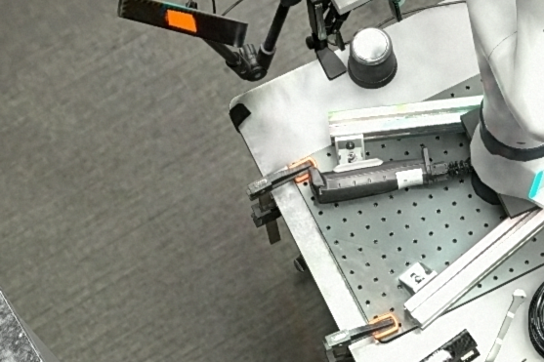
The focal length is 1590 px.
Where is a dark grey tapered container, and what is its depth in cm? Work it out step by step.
Position in the image: (362, 66)
Edge pixels: (372, 26), (372, 88)
Apparent size = 88 − 26 = 62 px
Real size ≈ 9.4 cm
Depth = focal length × real size ÷ apparent size = 1590 × 9.4 ÷ 62 = 241.1 cm
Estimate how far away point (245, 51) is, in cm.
231.9
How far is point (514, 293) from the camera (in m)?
2.26
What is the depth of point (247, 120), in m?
2.35
